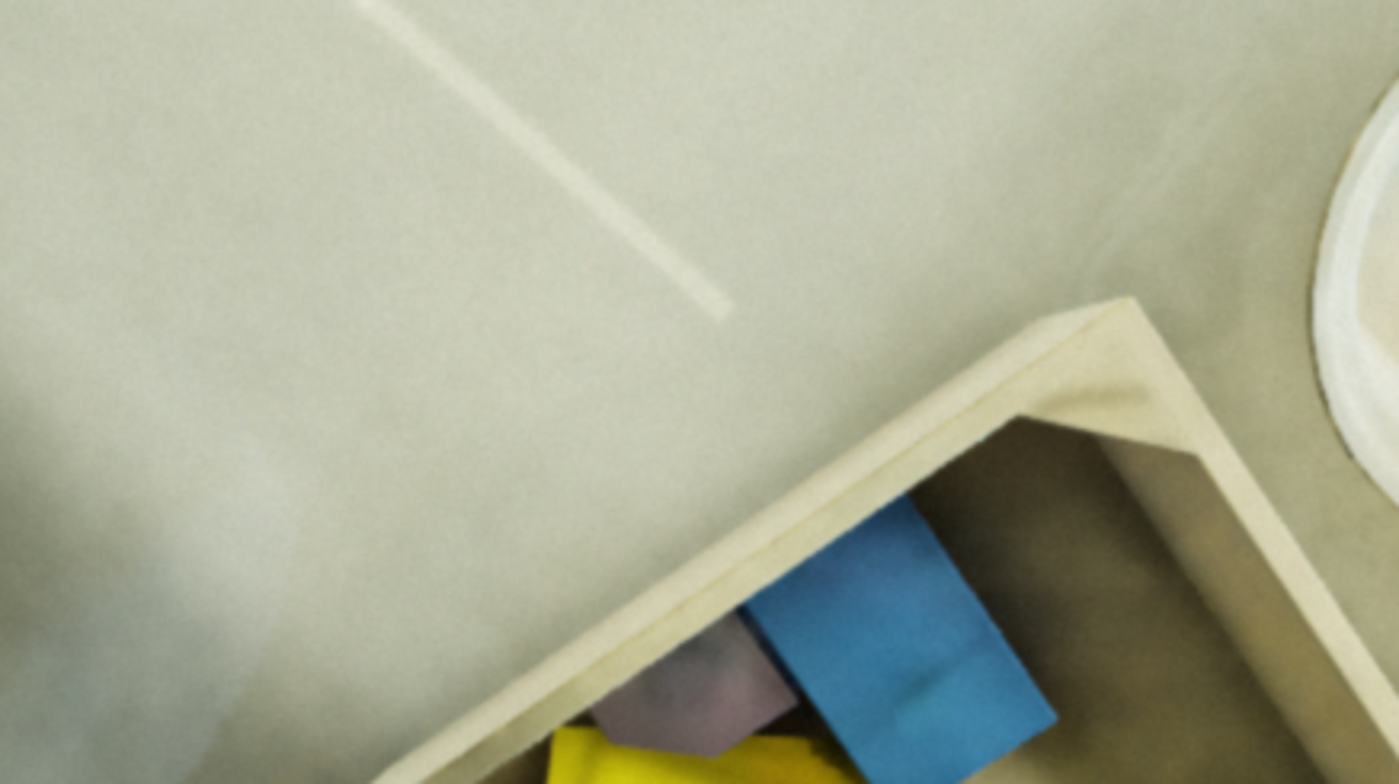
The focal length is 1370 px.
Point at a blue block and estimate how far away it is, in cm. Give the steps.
Pixel: (907, 737)
Endpoints: (819, 714), (982, 605)
Apparent size = sqrt((982 - 819)^2 + (714 - 605)^2) = 196 px
Physical size ≈ 2.9 cm
Distance from the camera = focal length * physical size / apparent size = 1370 * 2.9 / 196 = 20.3 cm
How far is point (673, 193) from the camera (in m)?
0.217
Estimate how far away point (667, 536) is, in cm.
22.5
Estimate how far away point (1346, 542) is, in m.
0.219
